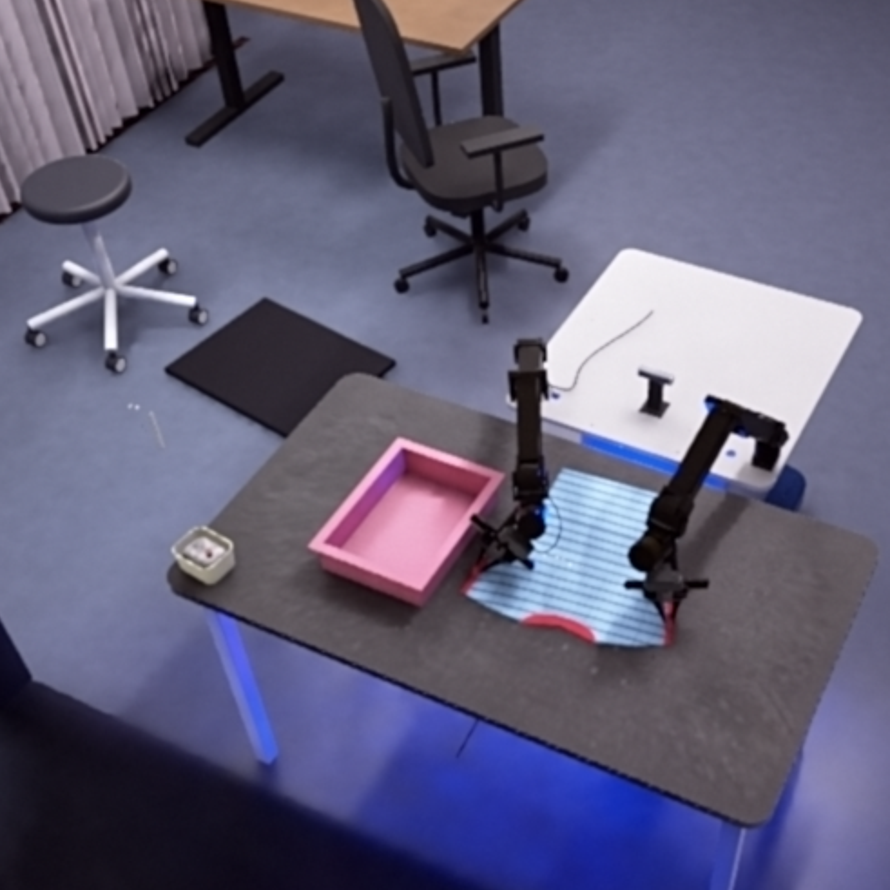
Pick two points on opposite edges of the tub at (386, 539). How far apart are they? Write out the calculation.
Real size ≈ 27.8 cm
Edge pixels: (361, 483), (459, 554)
Size in pixels = sqrt((459 - 361)^2 + (554 - 483)^2) = 121 px
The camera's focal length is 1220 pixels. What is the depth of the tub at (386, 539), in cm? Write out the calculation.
Depth = focal length * real size / size in pixels = 1220 * 27.8 / 121 = 280.3 cm
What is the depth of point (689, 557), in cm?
262.7
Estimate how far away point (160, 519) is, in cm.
377.1
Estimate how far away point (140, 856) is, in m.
3.008
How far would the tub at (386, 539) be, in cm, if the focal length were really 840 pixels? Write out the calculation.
Depth = focal length * real size / size in pixels = 840 * 27.8 / 121 = 193.0 cm
